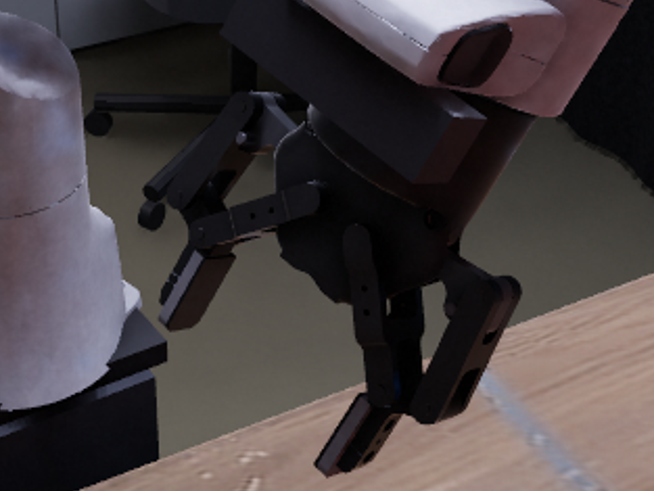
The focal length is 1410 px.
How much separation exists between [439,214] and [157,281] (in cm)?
201.3

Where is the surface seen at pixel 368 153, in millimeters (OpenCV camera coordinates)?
(15, -32, 497)

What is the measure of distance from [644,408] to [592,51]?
1.695 feet

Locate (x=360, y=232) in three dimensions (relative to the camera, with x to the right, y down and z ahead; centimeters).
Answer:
(1.2, -0.5, 52.0)

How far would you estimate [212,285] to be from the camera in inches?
23.07

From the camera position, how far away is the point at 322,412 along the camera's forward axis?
94.6 centimetres

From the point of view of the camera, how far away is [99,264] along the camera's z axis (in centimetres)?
93.8

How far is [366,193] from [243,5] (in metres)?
0.093

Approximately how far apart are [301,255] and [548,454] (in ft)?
1.401

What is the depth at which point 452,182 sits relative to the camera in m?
0.502

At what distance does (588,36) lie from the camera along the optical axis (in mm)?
483

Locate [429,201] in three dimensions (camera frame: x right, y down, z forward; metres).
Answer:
(0.036, -0.016, 0.503)

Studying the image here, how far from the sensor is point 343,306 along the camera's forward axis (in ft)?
8.064

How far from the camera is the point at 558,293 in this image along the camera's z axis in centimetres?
251.2

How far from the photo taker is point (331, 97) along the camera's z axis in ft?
1.498

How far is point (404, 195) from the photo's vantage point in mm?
501
